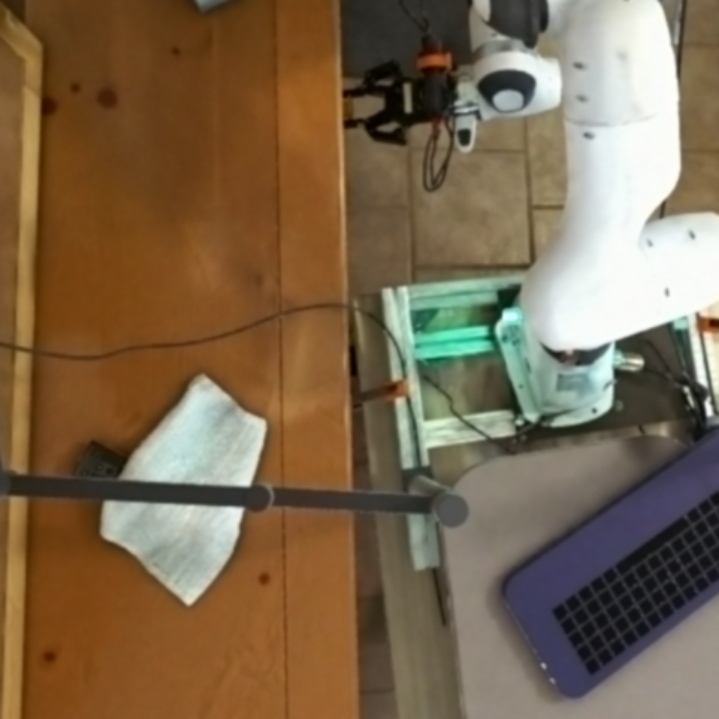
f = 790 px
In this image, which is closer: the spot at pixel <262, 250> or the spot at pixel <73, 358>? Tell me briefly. the spot at pixel <73, 358>
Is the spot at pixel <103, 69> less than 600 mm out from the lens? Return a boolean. False
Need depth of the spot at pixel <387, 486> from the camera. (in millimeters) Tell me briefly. Its depth is about 1174 mm.
